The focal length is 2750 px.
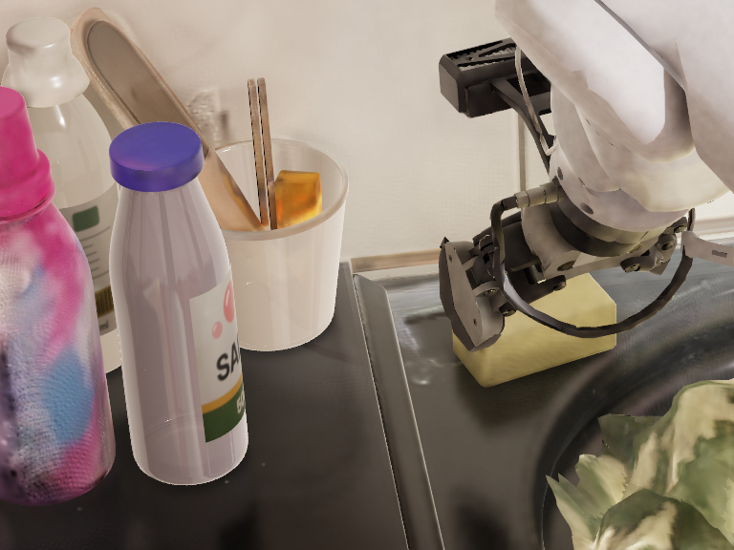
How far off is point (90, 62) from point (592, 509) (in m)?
0.376

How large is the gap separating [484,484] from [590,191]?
0.224 meters

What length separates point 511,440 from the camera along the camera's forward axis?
1.581 metres

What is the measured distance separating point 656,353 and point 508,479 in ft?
0.557

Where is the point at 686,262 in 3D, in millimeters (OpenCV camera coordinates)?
(169, -7, 1458)

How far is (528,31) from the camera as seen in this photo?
3.361 ft

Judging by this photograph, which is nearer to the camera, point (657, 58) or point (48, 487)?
point (657, 58)

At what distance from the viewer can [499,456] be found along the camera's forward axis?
1.569 metres

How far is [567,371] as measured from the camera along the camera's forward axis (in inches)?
64.21

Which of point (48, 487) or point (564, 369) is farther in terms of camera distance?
point (564, 369)

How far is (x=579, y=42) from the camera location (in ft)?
3.313

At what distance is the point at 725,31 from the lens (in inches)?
39.15

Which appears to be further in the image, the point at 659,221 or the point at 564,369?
the point at 564,369

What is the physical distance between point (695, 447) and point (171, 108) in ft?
1.180

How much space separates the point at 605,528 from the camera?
4.912 ft

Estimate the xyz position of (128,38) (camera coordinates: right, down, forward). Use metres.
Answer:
(-0.138, -0.136, 1.587)

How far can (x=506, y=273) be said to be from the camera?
150.1cm
